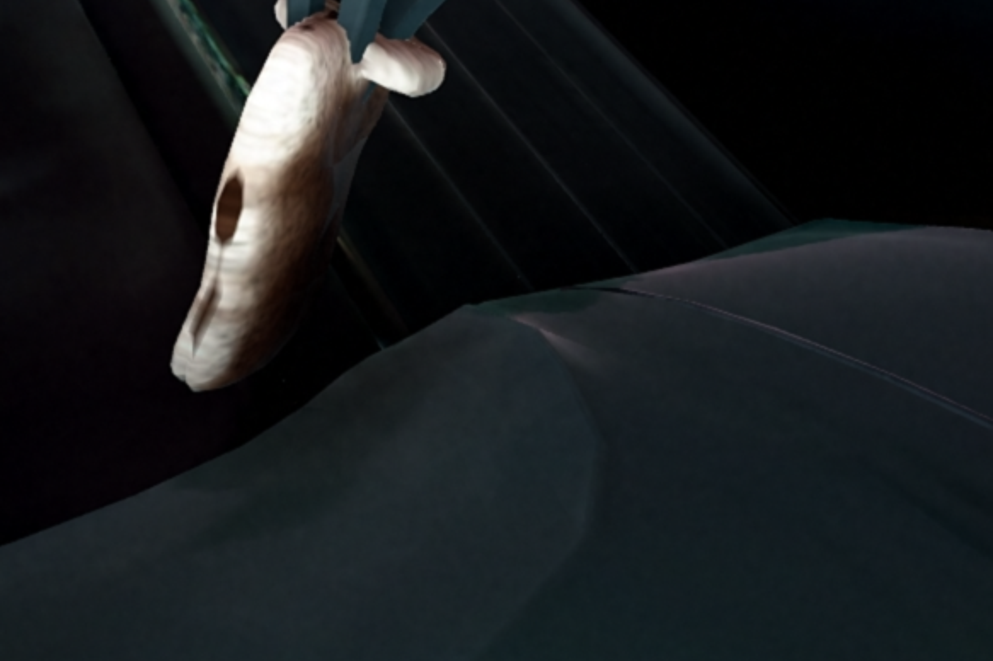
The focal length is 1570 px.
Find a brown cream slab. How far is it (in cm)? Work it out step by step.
Position in the image: (264, 276)
Opposite edges: (180, 378), (368, 44)
Span in pixels = √((368 - 180)² + (378 - 44)²) = 383 px
Physical span ≈ 9.0 cm
Depth = focal length × physical span / span in pixels = 1570 × 9.0 / 383 = 36.9 cm
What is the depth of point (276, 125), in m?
0.34
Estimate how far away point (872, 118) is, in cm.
91.0
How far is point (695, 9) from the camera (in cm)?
86.2
